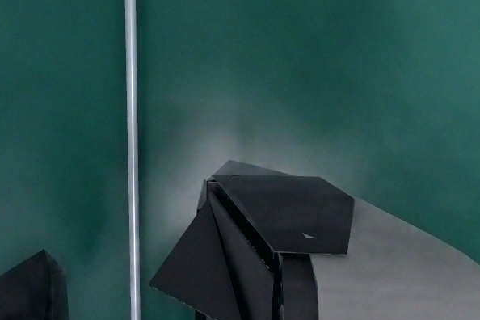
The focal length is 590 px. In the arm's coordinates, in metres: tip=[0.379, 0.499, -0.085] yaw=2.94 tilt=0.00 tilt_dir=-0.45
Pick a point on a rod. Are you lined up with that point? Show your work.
Rod: at (132, 19)
Spot straight below the gripper: (132, 272)
Error right in the image: about 0.001 m
Error up in the image: about 0.043 m
Image right, in the arm's axes = (cos(yaw), sin(yaw)) = (cos(2.94), sin(2.94)) = (-0.980, 0.200)
Image up, in the arm's axes = (-sin(yaw), cos(yaw)) = (-0.200, -0.980)
Move = error right * image right + error up * image up = 0.001 * (-0.980, 0.200) + 0.043 * (-0.200, -0.980) = (-0.010, -0.042) m
New position = tip + move = (0.379, 0.499) + (-0.010, -0.042) = (0.369, 0.457) m
Length of the move = sqrt((-0.010)^2 + (-0.042)^2) = 0.043 m
Lined up (within 0.02 m)? 0.043 >= 0.02, so no
